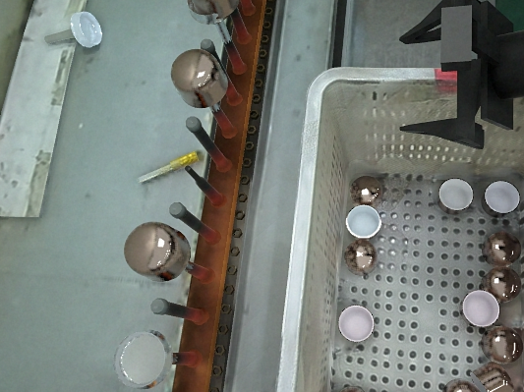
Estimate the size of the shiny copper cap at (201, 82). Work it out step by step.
Physical size ≈ 6.3 cm
Opposite edges: (183, 52), (214, 104)
Size in pixels = √((214 - 183)² + (104 - 52)²) = 61 px
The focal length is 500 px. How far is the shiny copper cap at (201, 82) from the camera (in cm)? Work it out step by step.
Distance from the camera = focal length × physical size / size in pixels = 500 × 6.3 / 61 = 51.6 cm
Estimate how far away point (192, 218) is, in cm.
56.3
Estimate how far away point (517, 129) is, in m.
0.66
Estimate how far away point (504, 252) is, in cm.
76.8
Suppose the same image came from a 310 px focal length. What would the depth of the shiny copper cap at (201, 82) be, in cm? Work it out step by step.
Distance from the camera = focal length × physical size / size in pixels = 310 × 6.3 / 61 = 32.0 cm
